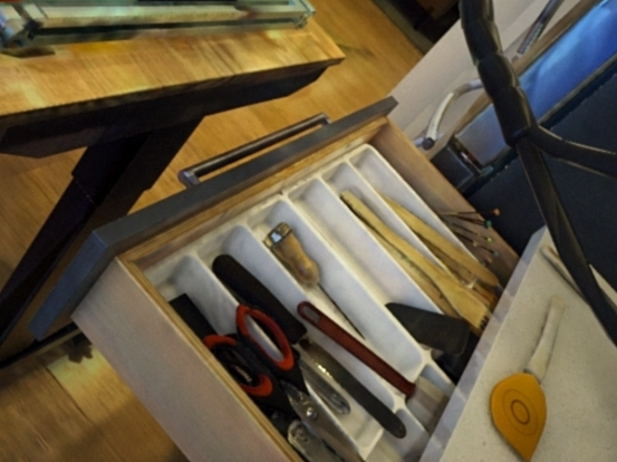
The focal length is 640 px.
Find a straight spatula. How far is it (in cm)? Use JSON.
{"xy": [238, 272], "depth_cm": 71.3}
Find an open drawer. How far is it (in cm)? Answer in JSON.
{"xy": [106, 302], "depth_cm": 56.9}
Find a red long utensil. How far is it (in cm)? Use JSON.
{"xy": [422, 408], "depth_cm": 72.0}
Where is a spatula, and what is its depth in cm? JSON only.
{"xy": [512, 419], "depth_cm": 61.5}
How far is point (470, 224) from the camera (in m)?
1.05
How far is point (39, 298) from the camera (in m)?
0.97
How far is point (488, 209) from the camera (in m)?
1.07
